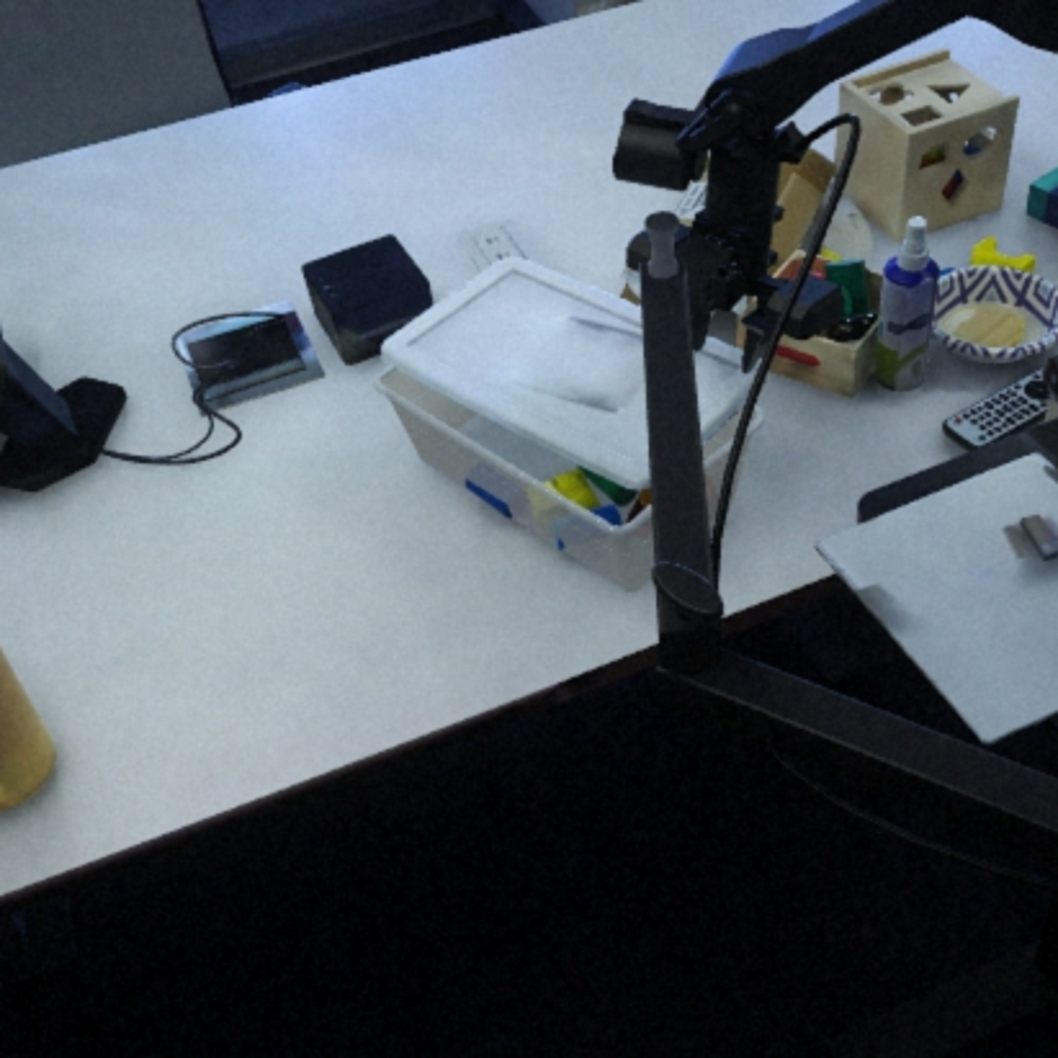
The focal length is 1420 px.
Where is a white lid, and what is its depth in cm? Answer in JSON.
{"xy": [492, 335], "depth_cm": 140.6}
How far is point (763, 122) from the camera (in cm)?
107.0
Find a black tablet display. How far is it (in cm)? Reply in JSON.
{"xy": [39, 446], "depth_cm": 152.3}
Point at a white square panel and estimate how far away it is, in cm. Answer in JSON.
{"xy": [1056, 613], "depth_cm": 103.0}
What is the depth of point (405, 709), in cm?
123.7
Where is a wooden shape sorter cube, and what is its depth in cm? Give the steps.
Pixel: (894, 127)
Edges: (903, 62), (957, 223)
Size in the image = sqrt((957 - 903)^2 + (223 - 62)^2) = 170 px
True size ≈ 19.5 cm
Distance = focal length * true size / size in the image = 1420 * 19.5 / 170 = 162.9 cm
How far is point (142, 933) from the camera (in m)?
1.965
